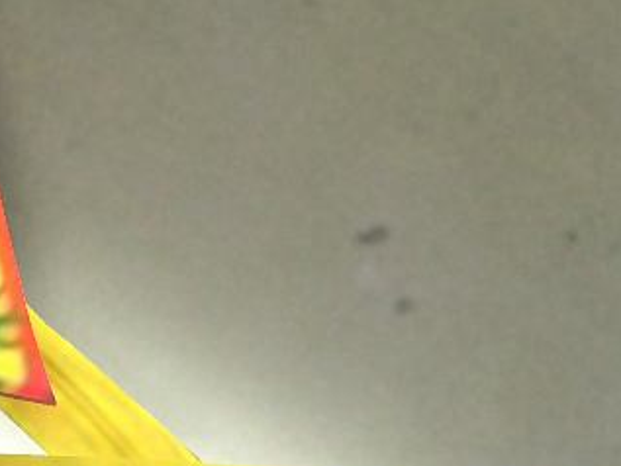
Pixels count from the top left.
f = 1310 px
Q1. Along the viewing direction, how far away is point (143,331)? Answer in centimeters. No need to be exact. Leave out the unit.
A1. 28

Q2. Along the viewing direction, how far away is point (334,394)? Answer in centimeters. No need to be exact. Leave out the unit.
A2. 29

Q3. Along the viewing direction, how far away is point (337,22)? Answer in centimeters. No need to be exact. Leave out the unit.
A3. 31

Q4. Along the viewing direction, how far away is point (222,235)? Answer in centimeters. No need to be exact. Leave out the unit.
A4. 29

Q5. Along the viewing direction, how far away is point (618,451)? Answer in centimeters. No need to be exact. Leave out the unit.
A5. 30

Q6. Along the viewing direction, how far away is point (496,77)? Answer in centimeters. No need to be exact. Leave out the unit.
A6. 31

